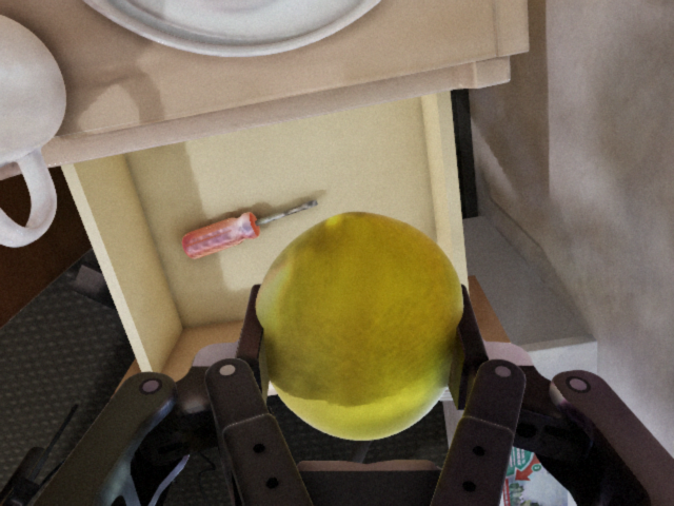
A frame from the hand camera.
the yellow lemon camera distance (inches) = 5.5
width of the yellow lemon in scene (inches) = 2.3
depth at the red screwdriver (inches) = 20.8
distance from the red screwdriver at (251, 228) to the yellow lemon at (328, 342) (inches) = 15.8
